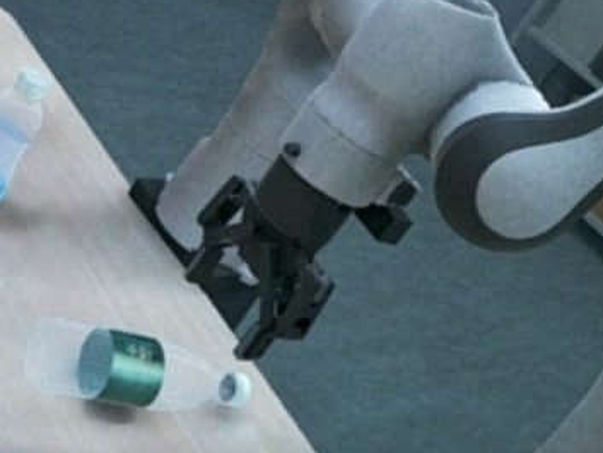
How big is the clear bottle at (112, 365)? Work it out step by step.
Actual size ~ 20.8 cm
Edges: (23, 349), (235, 387)
Size in the image = sqrt((235 - 23)**2 + (387 - 349)**2) = 215 px
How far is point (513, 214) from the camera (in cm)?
73.4
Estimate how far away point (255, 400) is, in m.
1.11
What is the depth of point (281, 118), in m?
1.19
